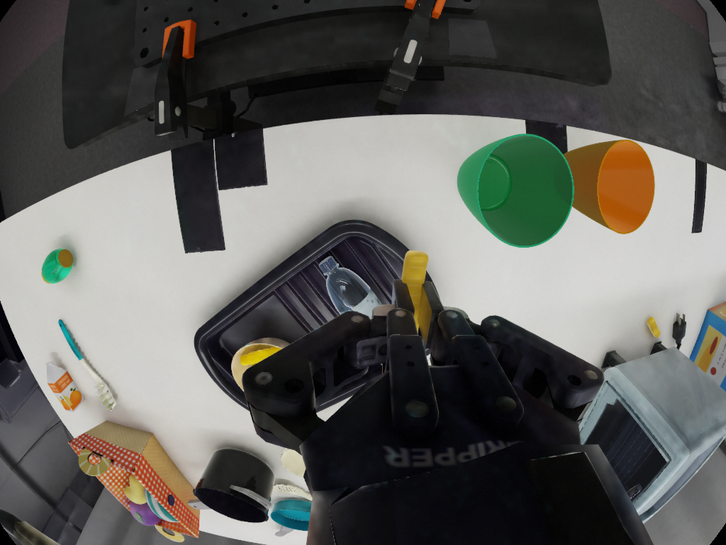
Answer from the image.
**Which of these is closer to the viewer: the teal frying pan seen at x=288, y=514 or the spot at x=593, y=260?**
the spot at x=593, y=260

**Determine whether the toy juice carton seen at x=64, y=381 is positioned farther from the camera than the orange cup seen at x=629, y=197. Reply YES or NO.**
YES

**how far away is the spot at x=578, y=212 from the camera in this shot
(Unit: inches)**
10 inches

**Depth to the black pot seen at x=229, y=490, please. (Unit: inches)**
12 inches

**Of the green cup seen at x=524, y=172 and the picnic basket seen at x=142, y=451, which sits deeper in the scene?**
the picnic basket

